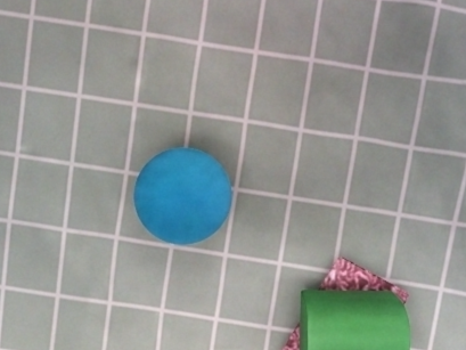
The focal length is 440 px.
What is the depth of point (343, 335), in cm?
27.4
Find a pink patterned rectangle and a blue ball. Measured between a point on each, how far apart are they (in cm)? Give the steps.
Pink patterned rectangle: at (343, 276), depth ≈ 30.7 cm
Blue ball: at (171, 190), depth ≈ 24.8 cm
Gap in the image plane ≈ 12.6 cm
Depth gap = 30.7 − 24.8 = 5.9 cm
Straight-line distance = √(gap in the image plane² + depth gap²) = √(12.6² + 5.9²) = 13.9 cm
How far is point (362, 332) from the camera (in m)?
0.274
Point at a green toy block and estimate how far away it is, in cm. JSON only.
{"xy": [365, 331], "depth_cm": 27.4}
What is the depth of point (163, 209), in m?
0.250
